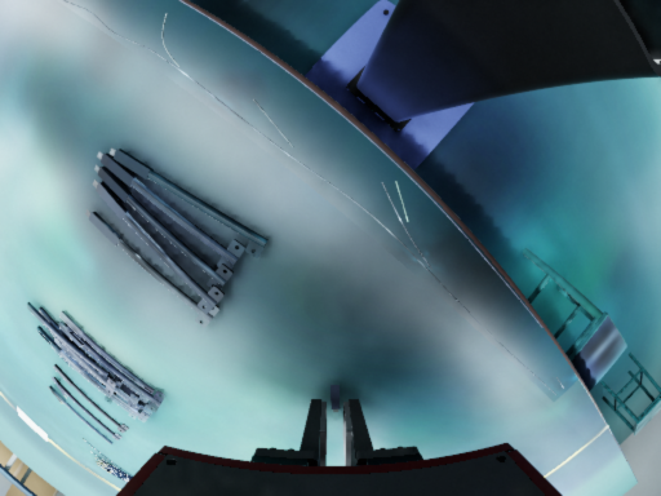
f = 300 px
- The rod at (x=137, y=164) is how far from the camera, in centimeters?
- Estimated at 12.0cm.
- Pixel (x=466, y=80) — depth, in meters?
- About 0.292m.
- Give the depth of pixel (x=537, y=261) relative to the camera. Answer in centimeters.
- That's 86.6cm.
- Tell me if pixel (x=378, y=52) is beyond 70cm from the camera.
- nope
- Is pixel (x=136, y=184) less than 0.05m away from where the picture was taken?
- nope
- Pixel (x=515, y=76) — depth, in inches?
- Estimated at 8.3in.
